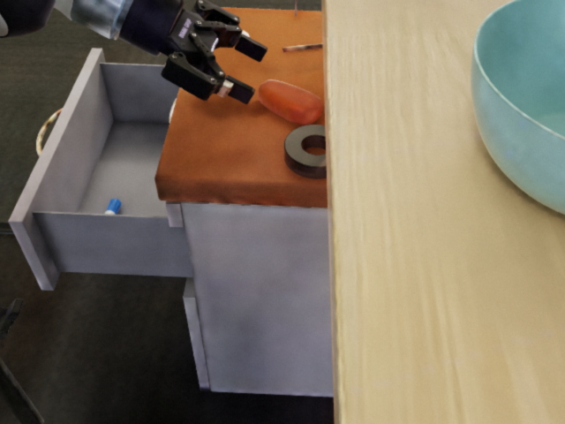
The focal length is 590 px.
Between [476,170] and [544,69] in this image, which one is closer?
[476,170]

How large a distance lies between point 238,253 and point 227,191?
114 millimetres

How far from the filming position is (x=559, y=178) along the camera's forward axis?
0.292 m

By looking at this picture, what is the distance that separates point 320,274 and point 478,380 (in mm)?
519

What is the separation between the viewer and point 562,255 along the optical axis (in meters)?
0.314

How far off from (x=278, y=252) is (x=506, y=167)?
1.483 ft

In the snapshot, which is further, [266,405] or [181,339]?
[181,339]

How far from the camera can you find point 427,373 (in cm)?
26.6

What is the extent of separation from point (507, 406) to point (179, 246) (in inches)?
23.16

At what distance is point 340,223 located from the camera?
1.073 feet

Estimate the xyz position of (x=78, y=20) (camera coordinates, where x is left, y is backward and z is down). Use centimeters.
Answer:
(22.9, -66.5, -21.4)

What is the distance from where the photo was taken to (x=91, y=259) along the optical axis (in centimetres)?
82.2

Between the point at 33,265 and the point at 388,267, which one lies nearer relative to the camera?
the point at 388,267

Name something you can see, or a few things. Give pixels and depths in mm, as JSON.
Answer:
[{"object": "orange-brown rounded block", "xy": [291, 108], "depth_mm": 724}]

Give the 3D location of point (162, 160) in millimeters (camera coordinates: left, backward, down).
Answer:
(138, -686, -60)

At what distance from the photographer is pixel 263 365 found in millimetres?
968

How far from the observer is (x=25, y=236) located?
751mm

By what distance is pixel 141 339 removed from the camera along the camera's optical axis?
1156 millimetres
